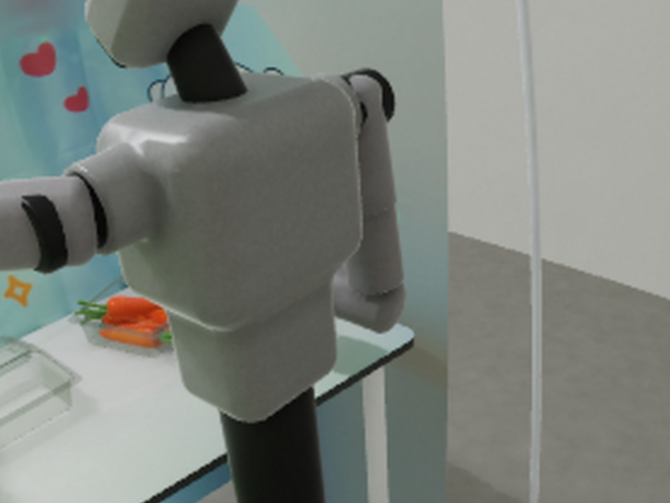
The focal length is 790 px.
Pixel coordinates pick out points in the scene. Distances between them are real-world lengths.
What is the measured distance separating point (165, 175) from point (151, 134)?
0.052m

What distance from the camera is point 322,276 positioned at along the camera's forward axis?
91.9 cm

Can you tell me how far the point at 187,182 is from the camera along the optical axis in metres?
0.744

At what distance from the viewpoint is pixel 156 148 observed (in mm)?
759

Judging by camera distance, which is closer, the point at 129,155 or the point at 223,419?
the point at 129,155

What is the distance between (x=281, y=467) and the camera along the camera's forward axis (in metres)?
1.002

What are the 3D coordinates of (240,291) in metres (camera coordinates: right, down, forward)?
(-0.096, 0.040, 0.805)

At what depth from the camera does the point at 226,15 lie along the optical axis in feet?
2.740

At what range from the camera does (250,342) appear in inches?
34.48

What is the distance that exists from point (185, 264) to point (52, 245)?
144 mm

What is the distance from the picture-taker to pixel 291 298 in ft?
2.921

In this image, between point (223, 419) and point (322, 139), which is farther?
point (223, 419)

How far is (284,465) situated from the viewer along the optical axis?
3.288 feet

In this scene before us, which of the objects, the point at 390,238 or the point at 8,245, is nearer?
the point at 8,245

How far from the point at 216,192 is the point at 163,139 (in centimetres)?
7.6

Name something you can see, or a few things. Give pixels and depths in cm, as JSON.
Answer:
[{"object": "clear plastic box", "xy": [143, 344], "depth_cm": 137.6}]

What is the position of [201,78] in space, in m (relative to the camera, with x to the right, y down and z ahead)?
(-0.138, -0.185, 0.820)

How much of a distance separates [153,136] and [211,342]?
0.252 meters
